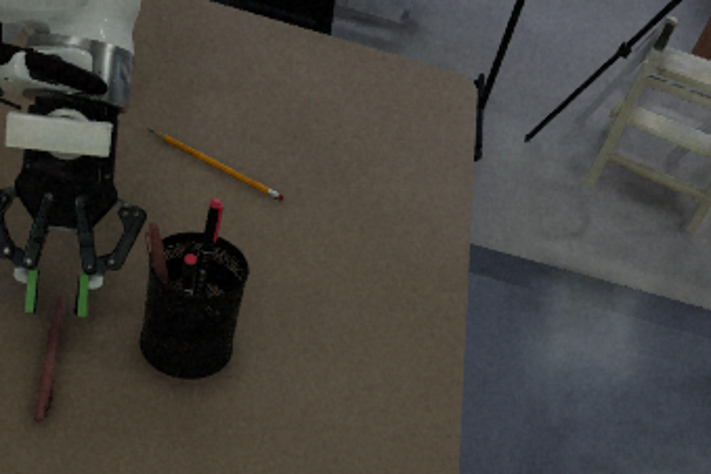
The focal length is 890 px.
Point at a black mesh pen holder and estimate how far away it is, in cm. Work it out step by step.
Location: (162, 324)
Opposite edges: (147, 296), (239, 315)
Size in the image = sqrt((239 - 147)^2 + (315 - 296)^2) = 94 px
True size ≈ 7.9 cm
Distance = focal length * true size / size in the image = 890 * 7.9 / 94 = 74.8 cm
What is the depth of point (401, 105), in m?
1.216
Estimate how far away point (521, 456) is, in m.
2.018
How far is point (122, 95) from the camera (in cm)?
75.1
